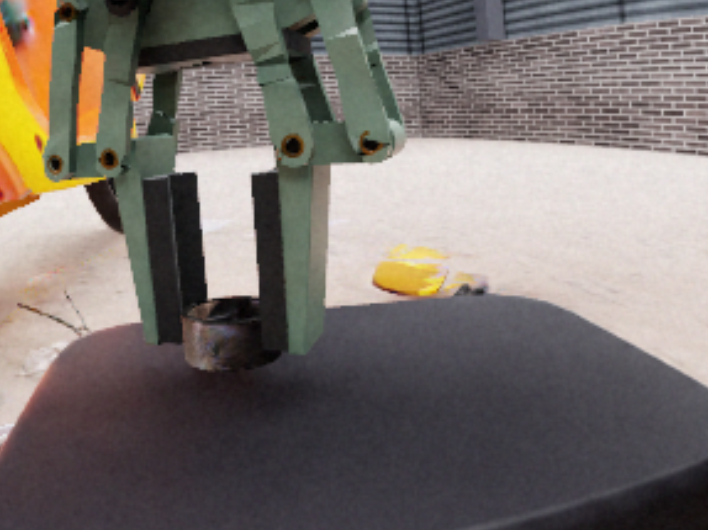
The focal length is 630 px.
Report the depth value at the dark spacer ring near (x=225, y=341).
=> About 17.0 cm.
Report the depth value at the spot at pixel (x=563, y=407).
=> About 16.7 cm.
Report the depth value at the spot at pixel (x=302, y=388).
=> About 18.5 cm.
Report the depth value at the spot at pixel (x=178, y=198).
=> About 18.3 cm.
